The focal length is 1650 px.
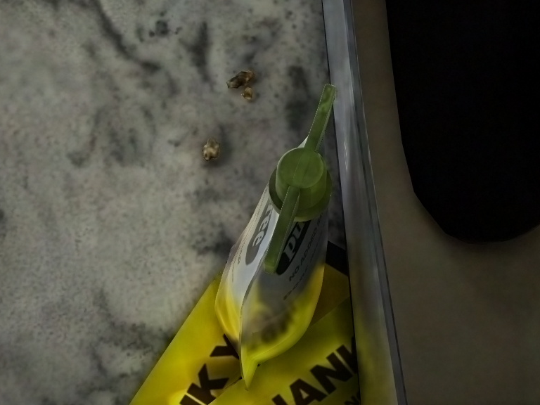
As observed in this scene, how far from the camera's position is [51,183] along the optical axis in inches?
24.74

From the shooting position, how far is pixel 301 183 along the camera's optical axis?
1.620 feet

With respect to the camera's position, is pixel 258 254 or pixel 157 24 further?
pixel 157 24

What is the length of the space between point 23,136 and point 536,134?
19.5 cm

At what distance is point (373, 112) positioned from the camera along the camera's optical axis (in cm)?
63.6

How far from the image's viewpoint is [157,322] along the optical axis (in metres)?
0.61

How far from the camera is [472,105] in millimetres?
605

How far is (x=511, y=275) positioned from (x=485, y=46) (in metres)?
0.09

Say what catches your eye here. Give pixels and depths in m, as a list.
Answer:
- brown crumb [234, 82]: 0.639 m

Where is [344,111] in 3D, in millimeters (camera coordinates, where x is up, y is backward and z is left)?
(32, -583, -26)

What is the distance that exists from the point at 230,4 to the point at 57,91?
0.08 metres

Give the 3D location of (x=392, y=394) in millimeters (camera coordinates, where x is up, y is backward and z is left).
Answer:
(-58, -495, -37)

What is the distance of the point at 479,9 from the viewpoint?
608mm

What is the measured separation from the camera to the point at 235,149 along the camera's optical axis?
0.64 metres

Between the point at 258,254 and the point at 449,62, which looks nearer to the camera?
the point at 258,254

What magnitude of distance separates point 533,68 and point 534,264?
0.255 feet

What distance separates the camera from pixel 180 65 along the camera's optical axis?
0.65 meters
